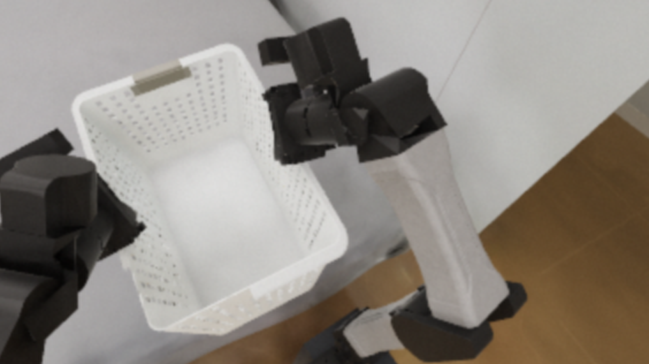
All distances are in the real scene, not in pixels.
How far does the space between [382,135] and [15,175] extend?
29.1cm

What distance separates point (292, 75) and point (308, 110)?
830mm

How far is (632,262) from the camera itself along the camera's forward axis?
5.637 ft

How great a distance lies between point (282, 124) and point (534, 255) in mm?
1564

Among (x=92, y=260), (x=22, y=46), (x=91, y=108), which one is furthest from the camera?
(x=22, y=46)

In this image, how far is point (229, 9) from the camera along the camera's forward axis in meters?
1.35

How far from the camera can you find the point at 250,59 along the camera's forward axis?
1.21 meters

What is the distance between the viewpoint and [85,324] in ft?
2.29

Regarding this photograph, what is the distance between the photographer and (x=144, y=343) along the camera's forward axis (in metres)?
0.70

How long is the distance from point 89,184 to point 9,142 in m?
0.82

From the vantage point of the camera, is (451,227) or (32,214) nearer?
(32,214)

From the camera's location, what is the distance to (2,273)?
10.48 inches

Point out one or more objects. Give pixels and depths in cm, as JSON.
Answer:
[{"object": "white laundry basket", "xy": [220, 195], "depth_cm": 74.0}]

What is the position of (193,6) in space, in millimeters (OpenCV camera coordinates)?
(-458, -611, 1325)

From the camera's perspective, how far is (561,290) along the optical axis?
157.4cm

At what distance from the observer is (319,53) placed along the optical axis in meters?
0.36

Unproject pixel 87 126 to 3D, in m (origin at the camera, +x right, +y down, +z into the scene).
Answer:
(-0.338, -0.079, 0.531)

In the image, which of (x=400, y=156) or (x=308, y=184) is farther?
(x=308, y=184)
